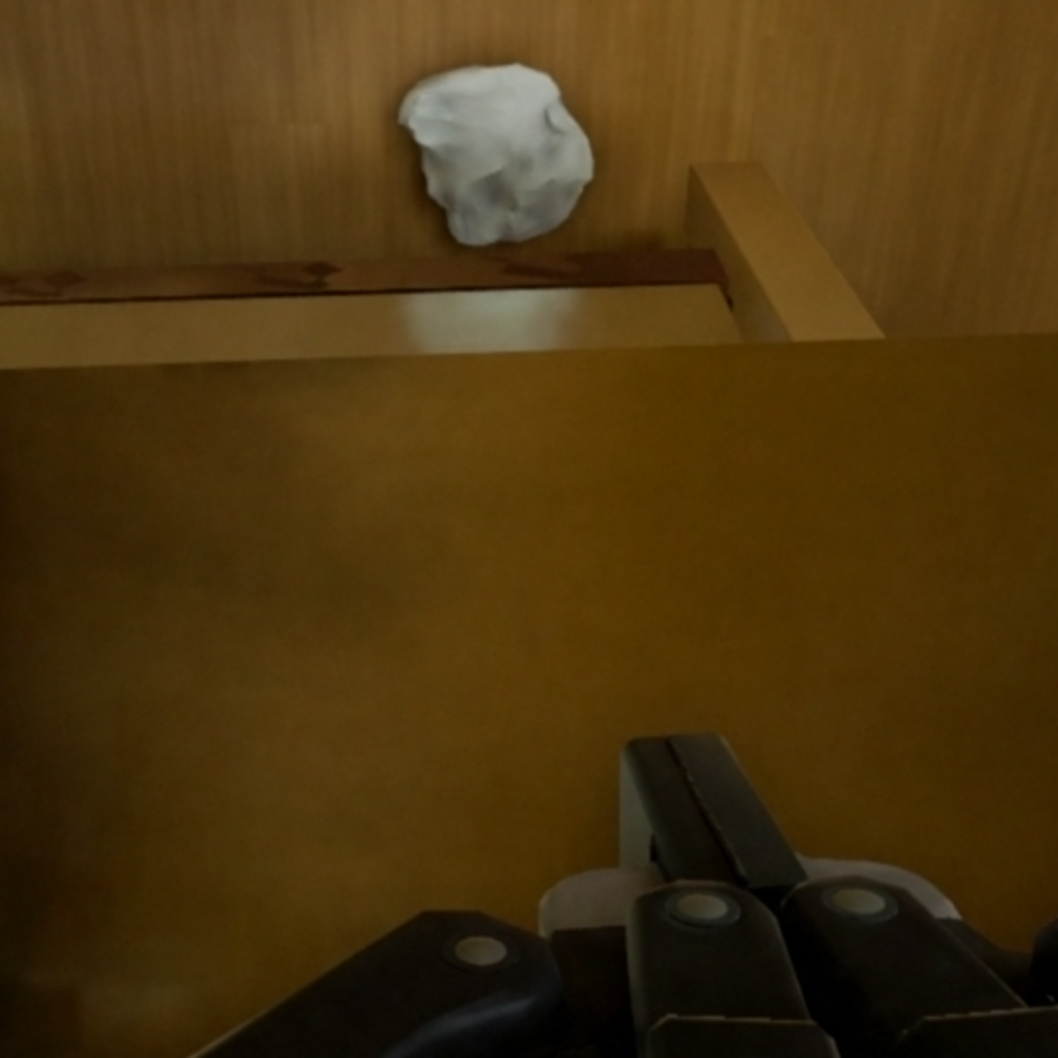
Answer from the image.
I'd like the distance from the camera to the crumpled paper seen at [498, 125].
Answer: 0.893 metres
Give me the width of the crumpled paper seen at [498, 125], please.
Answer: 0.095 metres
